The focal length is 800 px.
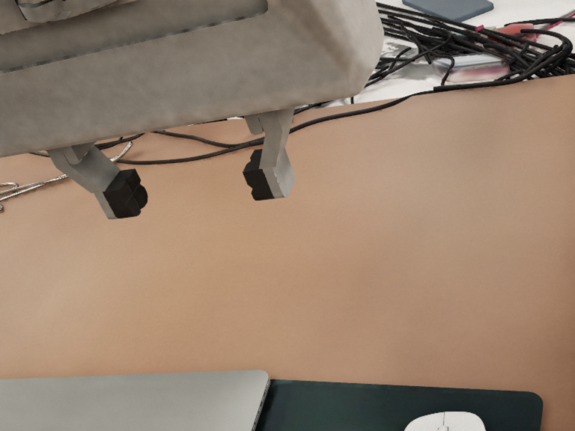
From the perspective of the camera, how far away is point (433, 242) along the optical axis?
0.73 metres

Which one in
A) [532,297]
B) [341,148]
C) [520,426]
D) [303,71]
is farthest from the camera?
[341,148]

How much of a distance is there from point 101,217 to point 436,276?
45.3 centimetres

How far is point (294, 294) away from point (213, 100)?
17.38 inches

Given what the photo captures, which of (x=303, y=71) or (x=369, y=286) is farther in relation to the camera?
(x=369, y=286)

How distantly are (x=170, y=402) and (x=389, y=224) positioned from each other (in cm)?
27.5

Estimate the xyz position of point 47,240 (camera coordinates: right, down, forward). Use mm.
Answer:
(-289, 30, 965)

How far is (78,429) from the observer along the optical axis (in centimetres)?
64.9

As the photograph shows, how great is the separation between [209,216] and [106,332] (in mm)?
187

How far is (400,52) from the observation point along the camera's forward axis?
1.10 metres

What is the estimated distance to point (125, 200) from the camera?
36.8 cm

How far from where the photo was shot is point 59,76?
0.32 metres

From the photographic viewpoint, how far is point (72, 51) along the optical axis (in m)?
0.32

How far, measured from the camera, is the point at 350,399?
60.4 centimetres

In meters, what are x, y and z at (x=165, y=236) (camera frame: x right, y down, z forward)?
(-0.135, 0.024, 0.888)

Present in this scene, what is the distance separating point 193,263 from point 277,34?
22.10 inches

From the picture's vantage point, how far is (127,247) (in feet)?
2.94

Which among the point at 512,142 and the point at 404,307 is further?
the point at 512,142

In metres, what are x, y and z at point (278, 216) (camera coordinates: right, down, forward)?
(-0.009, 0.001, 0.852)

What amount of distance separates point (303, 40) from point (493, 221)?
0.49 metres

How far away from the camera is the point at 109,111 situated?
1.072ft

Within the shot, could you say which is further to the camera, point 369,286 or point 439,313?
point 369,286

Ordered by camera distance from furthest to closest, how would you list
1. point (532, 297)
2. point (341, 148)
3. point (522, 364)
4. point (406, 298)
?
point (341, 148) > point (406, 298) > point (532, 297) > point (522, 364)
